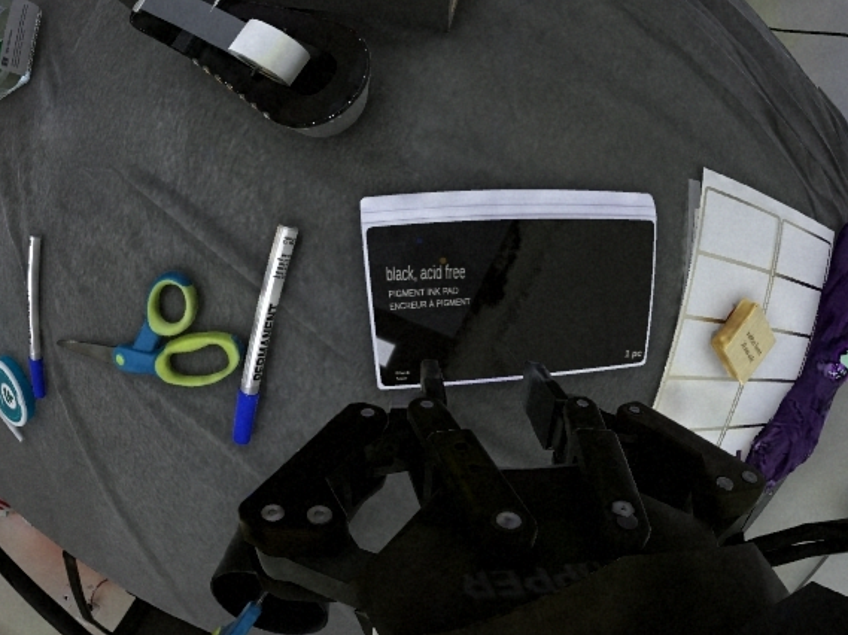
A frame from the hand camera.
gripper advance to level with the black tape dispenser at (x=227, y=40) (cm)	4.4
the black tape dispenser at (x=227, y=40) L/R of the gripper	left
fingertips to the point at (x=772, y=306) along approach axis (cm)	8.5
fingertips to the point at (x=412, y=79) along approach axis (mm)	93
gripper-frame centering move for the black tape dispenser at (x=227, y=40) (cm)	13.0 to the left and 17.4 up
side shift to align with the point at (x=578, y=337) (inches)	3.1 to the right
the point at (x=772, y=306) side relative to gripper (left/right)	right
